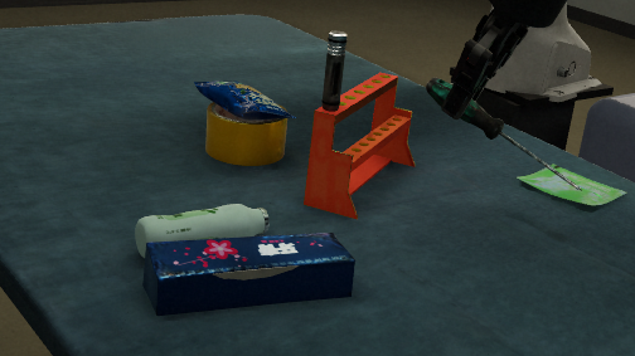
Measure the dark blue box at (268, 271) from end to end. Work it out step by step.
True size ~ 16.8 cm
Endpoints: (143, 279), (353, 267)
Size in the image = sqrt((353 - 143)**2 + (279 - 267)**2) = 210 px
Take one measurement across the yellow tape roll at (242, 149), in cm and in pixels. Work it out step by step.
True size ~ 8.7 cm
Endpoints: (206, 129), (284, 147)
Size in the image = sqrt((284 - 206)**2 + (147 - 129)**2) = 80 px
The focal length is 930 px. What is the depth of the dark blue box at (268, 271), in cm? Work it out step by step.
Distance from the camera = focal length * true size / size in the image = 930 * 16.8 / 210 = 74.4 cm
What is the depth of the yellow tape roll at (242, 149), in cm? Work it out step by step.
Distance from the camera = focal length * true size / size in the image = 930 * 8.7 / 80 = 101.1 cm
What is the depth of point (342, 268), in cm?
76.5
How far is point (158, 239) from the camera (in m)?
0.77
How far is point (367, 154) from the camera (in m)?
0.94
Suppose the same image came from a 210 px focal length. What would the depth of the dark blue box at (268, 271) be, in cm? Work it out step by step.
Distance from the camera = focal length * true size / size in the image = 210 * 16.8 / 210 = 16.8 cm
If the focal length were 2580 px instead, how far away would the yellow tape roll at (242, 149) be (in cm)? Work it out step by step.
Distance from the camera = focal length * true size / size in the image = 2580 * 8.7 / 80 = 280.6 cm
